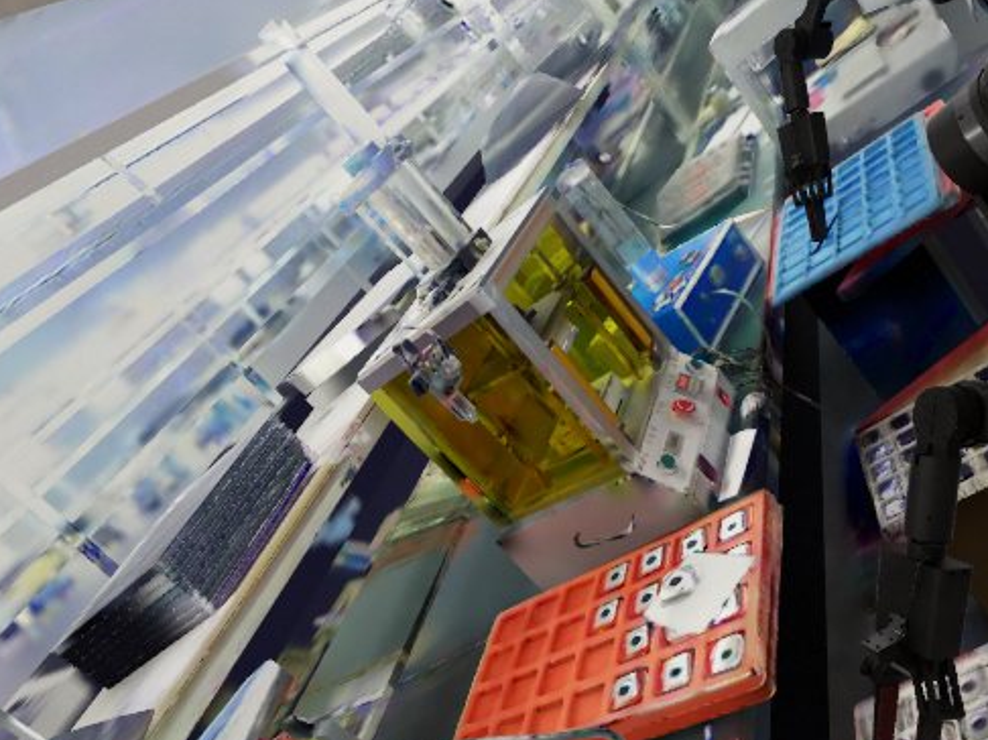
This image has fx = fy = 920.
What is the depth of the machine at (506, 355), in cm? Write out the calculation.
True span ≈ 43.6 cm
Opposite edges: (415, 443), (606, 262)
Span in pixels = √((606 − 415)² + (443 − 262)²) = 263 px
Depth = focal length × true span ÷ span in pixels = 920 × 43.6 ÷ 263 = 152.5 cm
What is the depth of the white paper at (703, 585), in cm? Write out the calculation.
True span ≈ 13.8 cm
Opposite edges: (665, 636), (726, 555)
Span in pixels = √((726 − 665)² + (636 − 555)²) = 101 px
Depth = focal length × true span ÷ span in pixels = 920 × 13.8 ÷ 101 = 125.7 cm
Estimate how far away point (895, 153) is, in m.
1.923
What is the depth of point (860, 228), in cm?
177.0
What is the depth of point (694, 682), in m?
1.076
